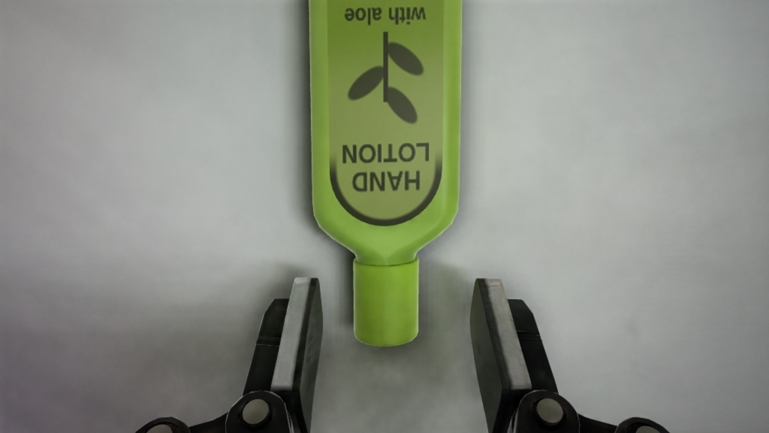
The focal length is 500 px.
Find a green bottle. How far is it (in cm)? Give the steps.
Position in the image: (392, 128)
Endpoints: (310, 132), (460, 132)
Apparent span = 460 - 310 = 150 px
Physical span: about 4.1 cm
Depth = focal length * physical span / apparent span = 500 * 4.1 / 150 = 13.7 cm
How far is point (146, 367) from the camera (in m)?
0.163
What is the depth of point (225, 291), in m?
0.160
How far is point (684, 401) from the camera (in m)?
0.168
